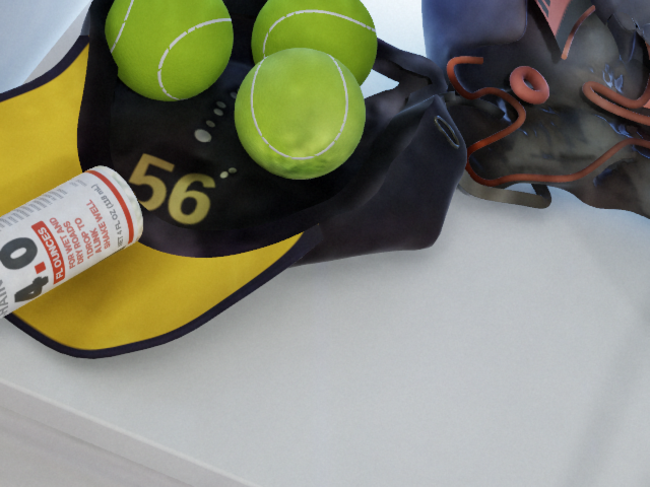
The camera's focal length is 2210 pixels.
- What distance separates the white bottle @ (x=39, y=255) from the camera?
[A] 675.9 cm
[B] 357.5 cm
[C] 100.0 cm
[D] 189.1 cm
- [C]
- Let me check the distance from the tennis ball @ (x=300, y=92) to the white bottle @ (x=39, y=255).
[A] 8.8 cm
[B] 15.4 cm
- [B]
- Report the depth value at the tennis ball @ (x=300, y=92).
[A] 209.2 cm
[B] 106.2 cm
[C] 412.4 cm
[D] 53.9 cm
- [B]
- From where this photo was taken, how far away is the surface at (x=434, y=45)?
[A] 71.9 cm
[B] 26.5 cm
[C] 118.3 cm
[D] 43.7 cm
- [C]
